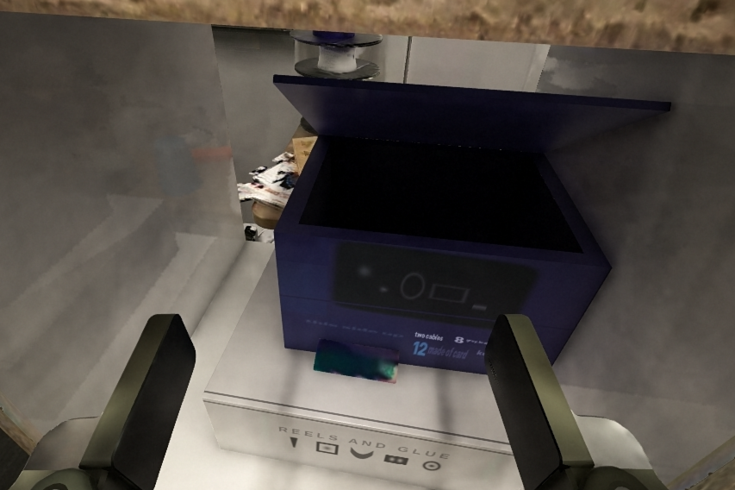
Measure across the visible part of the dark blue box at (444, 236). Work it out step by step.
Real span ≈ 17.7 cm
Opposite edges: (276, 224), (599, 247)
Span in the image = sqrt((599 - 276)^2 + (247 - 224)^2) = 324 px
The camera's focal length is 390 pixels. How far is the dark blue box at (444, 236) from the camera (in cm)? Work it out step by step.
Depth = focal length * real span / span in the image = 390 * 17.7 / 324 = 21.3 cm
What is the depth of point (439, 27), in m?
0.062
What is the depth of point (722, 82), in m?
0.143
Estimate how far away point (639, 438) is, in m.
0.166
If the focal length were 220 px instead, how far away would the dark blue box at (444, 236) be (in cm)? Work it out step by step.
Depth = focal length * real span / span in the image = 220 * 17.7 / 324 = 12.0 cm
